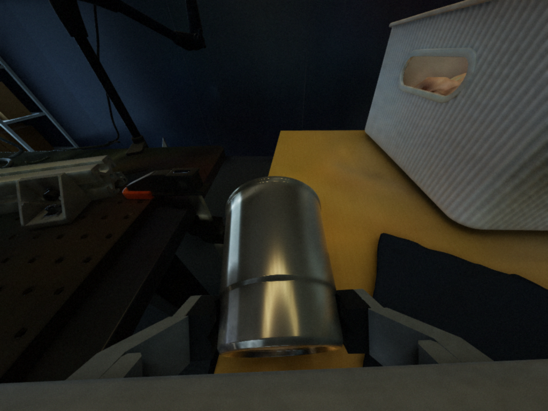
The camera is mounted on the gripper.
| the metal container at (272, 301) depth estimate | 5.4 cm |
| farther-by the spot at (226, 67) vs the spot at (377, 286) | 134.5 cm |
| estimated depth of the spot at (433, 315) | 10.8 cm |
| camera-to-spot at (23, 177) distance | 17.3 cm |
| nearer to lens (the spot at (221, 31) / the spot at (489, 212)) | the spot at (489, 212) |
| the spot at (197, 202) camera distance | 20.8 cm |
